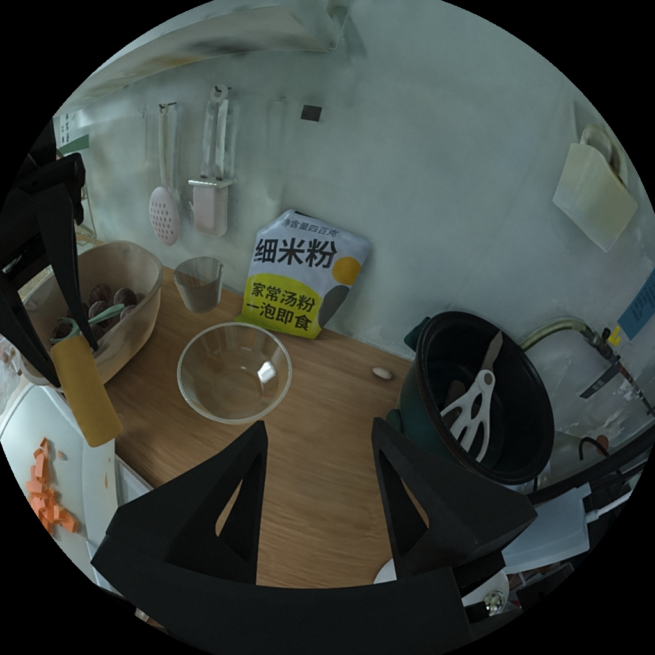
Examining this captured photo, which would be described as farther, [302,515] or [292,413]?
[292,413]

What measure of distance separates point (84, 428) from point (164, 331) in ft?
0.878

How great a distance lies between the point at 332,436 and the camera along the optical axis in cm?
26.2

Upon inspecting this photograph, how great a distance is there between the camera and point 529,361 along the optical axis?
0.244 metres

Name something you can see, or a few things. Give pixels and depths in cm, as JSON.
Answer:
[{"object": "clear bowl", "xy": [223, 383], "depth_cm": 26.9}, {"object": "white scissors", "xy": [487, 371], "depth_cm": 24.1}, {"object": "clear tumbler", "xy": [198, 288], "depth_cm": 29.3}, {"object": "yellow rounded block", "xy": [74, 359], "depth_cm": 6.7}, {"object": "noodle packet", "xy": [317, 271], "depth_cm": 28.3}, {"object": "skimmer", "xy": [168, 231], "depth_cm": 29.0}]

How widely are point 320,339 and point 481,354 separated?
0.241m

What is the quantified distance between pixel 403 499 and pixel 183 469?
232mm

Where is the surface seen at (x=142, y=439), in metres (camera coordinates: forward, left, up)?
(0.194, 0.210, -0.128)

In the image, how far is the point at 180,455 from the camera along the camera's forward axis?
0.199m

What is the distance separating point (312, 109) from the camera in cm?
17.0

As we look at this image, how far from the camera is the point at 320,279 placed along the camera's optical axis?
289 millimetres

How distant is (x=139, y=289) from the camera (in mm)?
305

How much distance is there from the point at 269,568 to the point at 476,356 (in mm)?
367

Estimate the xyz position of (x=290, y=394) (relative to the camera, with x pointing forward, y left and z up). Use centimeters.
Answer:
(28.7, 4.7, -8.4)

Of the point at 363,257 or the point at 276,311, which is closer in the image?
the point at 363,257

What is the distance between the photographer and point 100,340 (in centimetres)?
16.6

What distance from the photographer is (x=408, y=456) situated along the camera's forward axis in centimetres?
6.2

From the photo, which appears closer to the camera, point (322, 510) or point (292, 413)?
point (322, 510)
